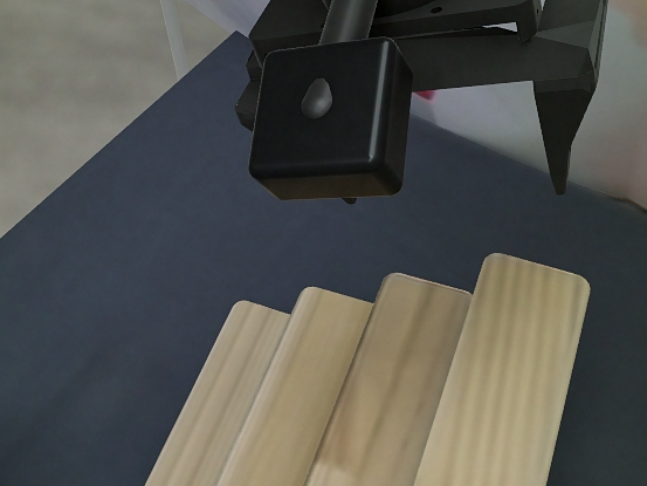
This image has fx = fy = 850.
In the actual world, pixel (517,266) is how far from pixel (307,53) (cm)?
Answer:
The straight-line distance between pixel (517,266) and pixel (307,53) is 23.9 centimeters.
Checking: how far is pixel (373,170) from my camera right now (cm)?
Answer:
The photo places pixel (373,170) at a depth of 23.1 centimeters.
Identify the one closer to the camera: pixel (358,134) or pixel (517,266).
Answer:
Out of pixel (358,134) and pixel (517,266), closest to the camera is pixel (358,134).
